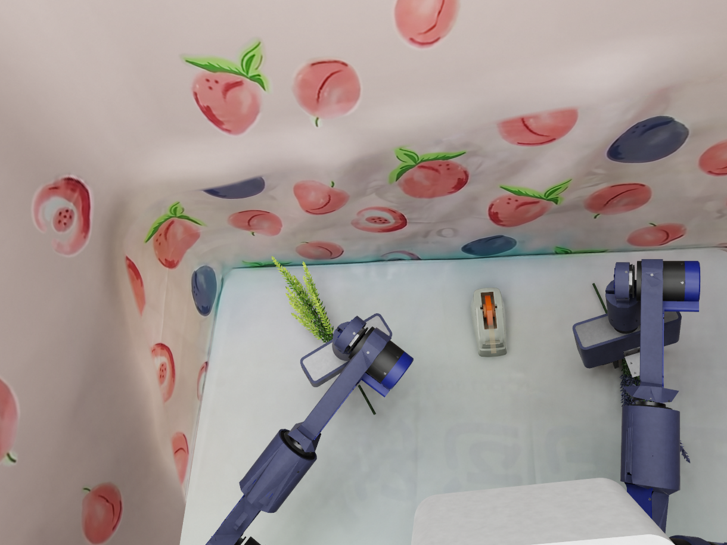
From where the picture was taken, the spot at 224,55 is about 0.723 m away.
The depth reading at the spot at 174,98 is 0.793 m.
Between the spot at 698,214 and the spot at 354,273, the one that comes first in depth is the spot at 698,214.
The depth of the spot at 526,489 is 0.293 m.
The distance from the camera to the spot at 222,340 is 1.224 m.
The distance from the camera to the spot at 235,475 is 1.091 m.
